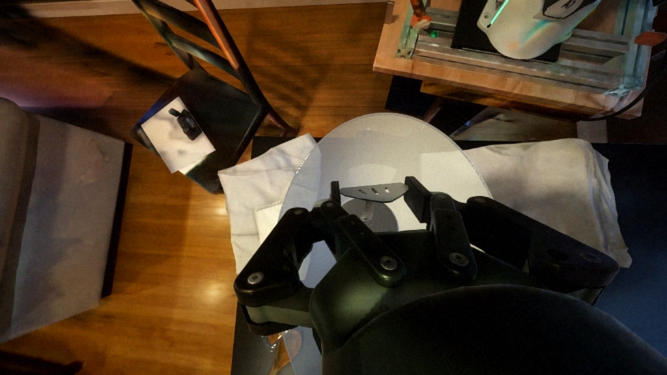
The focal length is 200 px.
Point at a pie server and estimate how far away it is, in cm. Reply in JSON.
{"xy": [397, 194], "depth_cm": 11.7}
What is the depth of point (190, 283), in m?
1.281
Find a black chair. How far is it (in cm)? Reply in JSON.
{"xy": [227, 104], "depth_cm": 87.7}
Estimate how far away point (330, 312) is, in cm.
6.4
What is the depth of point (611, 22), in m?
0.475
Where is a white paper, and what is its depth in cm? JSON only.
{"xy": [172, 142], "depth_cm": 88.3}
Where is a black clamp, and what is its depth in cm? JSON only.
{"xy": [184, 118], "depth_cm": 86.4}
